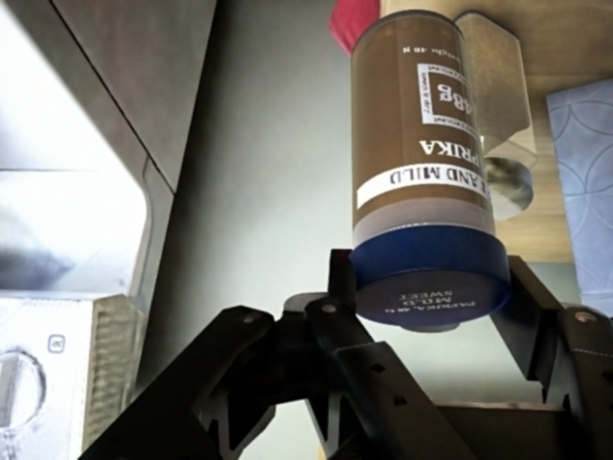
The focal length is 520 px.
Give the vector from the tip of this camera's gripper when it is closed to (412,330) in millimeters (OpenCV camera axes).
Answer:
(51, 68, 262)

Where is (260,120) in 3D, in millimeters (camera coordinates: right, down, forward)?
(-61, -144, 681)

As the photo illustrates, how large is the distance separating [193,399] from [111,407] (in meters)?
0.365

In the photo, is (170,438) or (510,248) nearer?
(170,438)

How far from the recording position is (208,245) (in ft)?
1.978

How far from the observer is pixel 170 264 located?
23.49 inches

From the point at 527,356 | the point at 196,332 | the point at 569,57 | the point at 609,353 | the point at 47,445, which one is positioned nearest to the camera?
the point at 609,353

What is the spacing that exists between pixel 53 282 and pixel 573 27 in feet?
1.418

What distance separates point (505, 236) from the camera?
499 millimetres

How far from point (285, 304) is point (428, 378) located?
0.413 meters

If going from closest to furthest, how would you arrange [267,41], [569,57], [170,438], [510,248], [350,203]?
[170,438], [569,57], [510,248], [350,203], [267,41]

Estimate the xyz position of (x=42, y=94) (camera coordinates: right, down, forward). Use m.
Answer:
(-0.180, -0.092, 0.353)

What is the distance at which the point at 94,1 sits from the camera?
0.383 metres

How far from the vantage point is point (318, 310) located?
0.122 m

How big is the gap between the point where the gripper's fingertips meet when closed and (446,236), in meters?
0.035

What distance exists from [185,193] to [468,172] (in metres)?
0.525

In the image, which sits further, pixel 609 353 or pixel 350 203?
pixel 350 203

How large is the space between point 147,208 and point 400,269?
37.9cm

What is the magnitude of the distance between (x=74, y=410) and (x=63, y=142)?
0.204 meters

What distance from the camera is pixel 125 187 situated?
1.494 ft

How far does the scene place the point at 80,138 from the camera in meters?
0.395

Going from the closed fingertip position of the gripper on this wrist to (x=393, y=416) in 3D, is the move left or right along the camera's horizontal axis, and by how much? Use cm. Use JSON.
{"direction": "left", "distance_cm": 2.3}

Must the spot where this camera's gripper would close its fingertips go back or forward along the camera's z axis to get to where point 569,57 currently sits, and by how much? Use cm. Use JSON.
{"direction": "forward", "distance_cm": 12.7}

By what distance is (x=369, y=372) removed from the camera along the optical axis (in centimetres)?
9.4

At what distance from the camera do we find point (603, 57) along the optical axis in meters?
0.297

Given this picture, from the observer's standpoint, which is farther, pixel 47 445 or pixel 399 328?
pixel 399 328

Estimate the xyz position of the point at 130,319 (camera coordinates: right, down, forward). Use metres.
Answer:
(-0.151, 0.077, 0.445)
